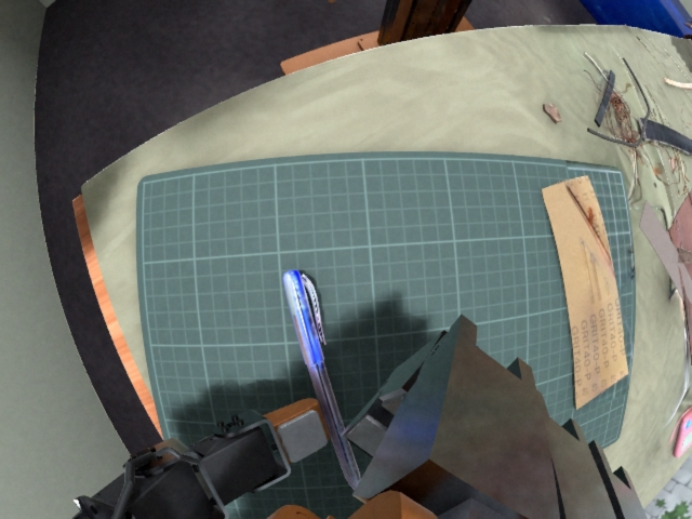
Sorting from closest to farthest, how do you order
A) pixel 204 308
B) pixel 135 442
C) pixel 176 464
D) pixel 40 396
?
pixel 176 464, pixel 204 308, pixel 40 396, pixel 135 442

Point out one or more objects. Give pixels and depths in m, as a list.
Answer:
- brown sandpaper sheet (577, 231): 0.224 m
- pen (328, 395): 0.163 m
- dark grey strip (612, 78): 0.236 m

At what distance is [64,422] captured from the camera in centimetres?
67.2

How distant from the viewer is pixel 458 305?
21.6cm

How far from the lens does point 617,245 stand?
0.229 m

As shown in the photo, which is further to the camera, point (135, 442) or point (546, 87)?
point (135, 442)

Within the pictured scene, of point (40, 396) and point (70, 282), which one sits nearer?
point (40, 396)

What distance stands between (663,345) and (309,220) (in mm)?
424

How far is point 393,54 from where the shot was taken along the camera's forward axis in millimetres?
227

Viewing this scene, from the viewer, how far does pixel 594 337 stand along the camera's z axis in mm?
220

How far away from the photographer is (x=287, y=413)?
150mm

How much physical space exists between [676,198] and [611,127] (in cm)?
15.2

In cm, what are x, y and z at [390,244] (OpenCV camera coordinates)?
(3.0, -1.0, 21.4)

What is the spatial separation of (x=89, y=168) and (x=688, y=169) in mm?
1663

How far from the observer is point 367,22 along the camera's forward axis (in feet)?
3.344

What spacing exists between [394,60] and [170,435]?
0.354 meters

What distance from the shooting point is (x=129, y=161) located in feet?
0.691

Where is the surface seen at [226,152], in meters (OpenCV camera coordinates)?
(-0.088, -0.079, 0.216)
